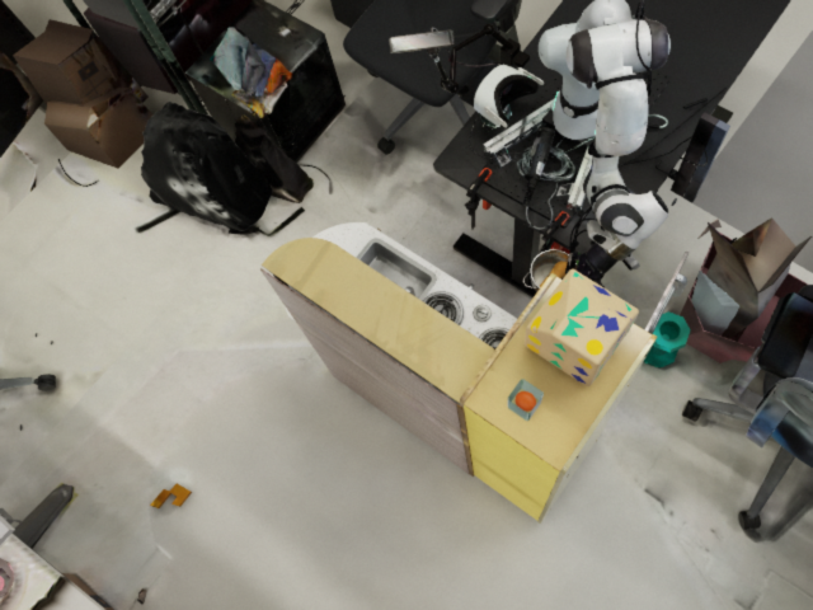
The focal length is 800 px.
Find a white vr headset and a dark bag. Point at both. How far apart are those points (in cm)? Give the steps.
White vr headset: pixel (508, 78), depth ≈ 229.4 cm
Dark bag: pixel (268, 158), depth ≈ 299.0 cm
Difference across the image ≈ 81.9 cm
Depth difference = 299.0 - 229.4 = 69.6 cm
Total distance = sqrt(difference across the image^2 + depth difference^2) = sqrt(81.9^2 + 69.6^2) = 107.5 cm
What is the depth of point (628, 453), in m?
2.719
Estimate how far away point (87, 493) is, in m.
2.866
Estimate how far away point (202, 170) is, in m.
2.902
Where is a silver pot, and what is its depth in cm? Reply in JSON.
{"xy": [544, 263], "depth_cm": 222.8}
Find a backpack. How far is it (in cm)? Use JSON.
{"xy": [202, 168], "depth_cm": 290.0}
